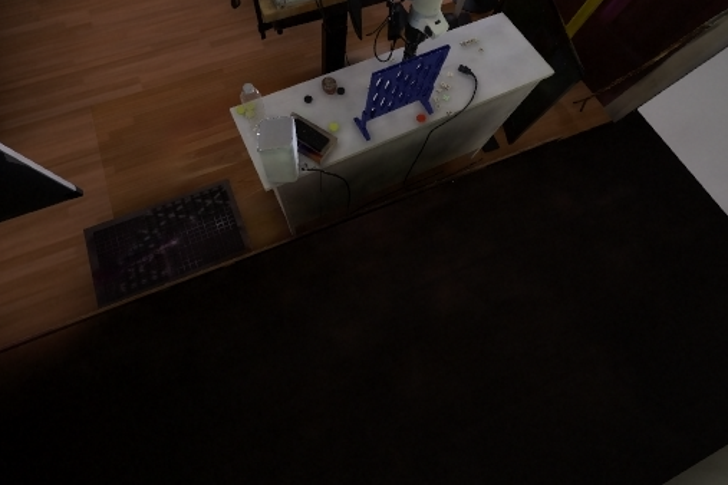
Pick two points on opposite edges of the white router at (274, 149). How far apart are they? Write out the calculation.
Real span ≈ 10.5 cm
Opposite edges: (258, 151), (296, 148)
Span in pixels = √((296 - 258)² + (151 - 148)²) = 38 px
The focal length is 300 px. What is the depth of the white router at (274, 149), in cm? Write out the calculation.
Distance = focal length · real span / span in pixels = 300 · 10.5 / 38 = 82.9 cm
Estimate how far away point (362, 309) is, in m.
1.492
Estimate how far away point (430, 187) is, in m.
1.654
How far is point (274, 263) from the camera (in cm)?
155.1
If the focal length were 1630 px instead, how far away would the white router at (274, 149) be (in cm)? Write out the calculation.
Distance = focal length · real span / span in pixels = 1630 · 10.5 / 38 = 450.4 cm
